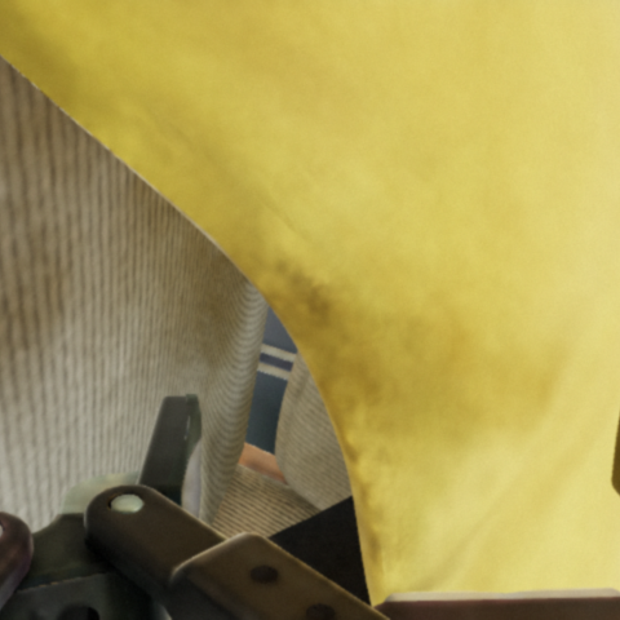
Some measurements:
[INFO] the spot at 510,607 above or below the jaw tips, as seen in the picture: below
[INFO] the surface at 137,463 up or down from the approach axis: down
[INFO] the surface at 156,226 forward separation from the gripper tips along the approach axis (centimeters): 7
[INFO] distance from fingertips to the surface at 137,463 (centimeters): 15
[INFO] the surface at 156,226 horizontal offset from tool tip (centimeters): 6 to the left
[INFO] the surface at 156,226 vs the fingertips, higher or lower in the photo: higher
